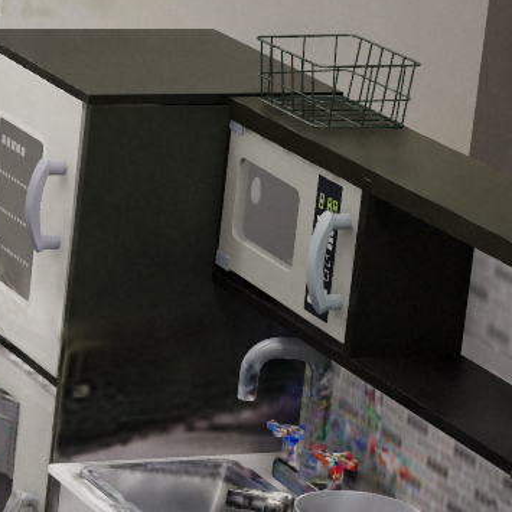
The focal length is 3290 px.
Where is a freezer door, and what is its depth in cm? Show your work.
Location: (22, 120)
Endpoints: (8, 340), (31, 72)
Span in the image = √((31 - 8)² + (340 - 72)²) = 269 px
Real span ≈ 28.2 cm
Depth = focal length × real span / span in the image = 3290 × 28.2 / 269 = 344.9 cm
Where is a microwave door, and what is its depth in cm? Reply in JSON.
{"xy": [309, 268], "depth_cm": 305.0}
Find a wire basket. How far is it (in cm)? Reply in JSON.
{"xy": [358, 126], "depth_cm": 315.7}
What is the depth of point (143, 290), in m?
3.283
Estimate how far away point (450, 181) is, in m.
2.991
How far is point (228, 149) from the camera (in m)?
3.280
